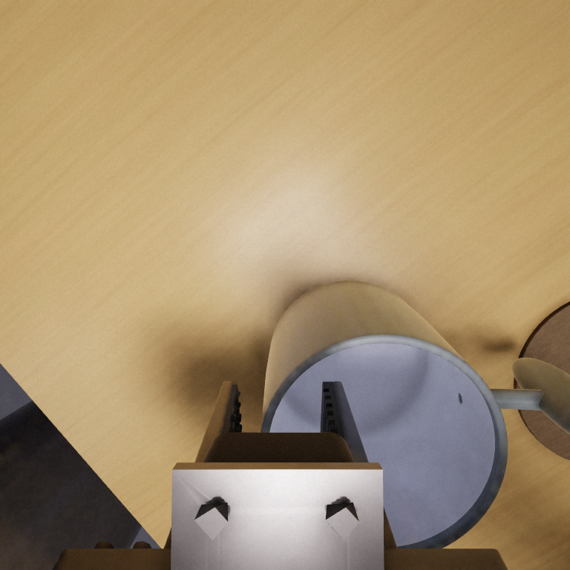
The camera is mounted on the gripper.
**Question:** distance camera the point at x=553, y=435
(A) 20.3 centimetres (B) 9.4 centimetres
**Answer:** (A)

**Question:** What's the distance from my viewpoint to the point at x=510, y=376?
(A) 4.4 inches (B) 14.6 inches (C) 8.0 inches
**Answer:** (C)

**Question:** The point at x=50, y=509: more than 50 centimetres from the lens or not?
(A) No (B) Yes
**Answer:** (A)

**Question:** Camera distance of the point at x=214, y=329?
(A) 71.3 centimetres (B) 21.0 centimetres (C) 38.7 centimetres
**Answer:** (B)

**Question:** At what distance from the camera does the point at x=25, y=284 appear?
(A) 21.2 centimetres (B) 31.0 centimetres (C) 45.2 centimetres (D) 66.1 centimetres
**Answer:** (A)

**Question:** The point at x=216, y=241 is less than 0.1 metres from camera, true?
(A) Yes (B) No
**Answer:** (B)

